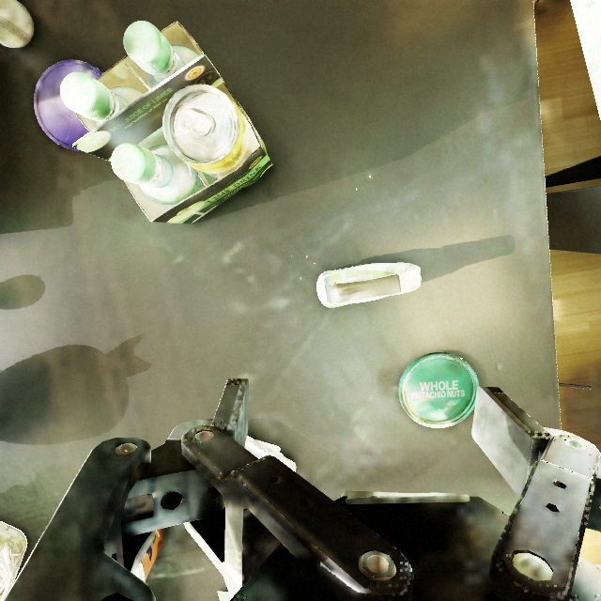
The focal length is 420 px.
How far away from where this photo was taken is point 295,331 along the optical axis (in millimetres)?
471

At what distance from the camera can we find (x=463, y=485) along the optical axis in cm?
49.4

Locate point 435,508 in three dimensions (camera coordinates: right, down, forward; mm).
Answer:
(29, 45, 92)

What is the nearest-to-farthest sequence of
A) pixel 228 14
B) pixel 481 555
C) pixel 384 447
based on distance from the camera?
pixel 481 555, pixel 228 14, pixel 384 447

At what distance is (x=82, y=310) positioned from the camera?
47.8 cm

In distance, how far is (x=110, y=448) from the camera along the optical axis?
104 mm

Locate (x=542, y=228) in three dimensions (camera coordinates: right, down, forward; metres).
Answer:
(0.252, -0.075, 0.441)

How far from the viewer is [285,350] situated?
0.476 metres

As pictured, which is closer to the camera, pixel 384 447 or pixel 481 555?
pixel 481 555

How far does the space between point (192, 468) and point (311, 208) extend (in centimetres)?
37.0

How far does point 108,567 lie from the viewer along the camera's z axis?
7.1 centimetres

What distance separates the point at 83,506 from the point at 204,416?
426 mm

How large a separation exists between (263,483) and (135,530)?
1.62 inches

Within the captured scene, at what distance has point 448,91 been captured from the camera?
422 millimetres

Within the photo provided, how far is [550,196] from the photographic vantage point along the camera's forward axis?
2.006ft

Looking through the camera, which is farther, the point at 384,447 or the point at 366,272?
the point at 384,447

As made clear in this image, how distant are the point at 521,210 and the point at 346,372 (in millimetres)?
252

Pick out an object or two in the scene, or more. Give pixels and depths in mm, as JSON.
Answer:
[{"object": "white scrub brush", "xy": [368, 288], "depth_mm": 392}, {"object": "green round lid", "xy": [432, 391], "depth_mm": 471}]
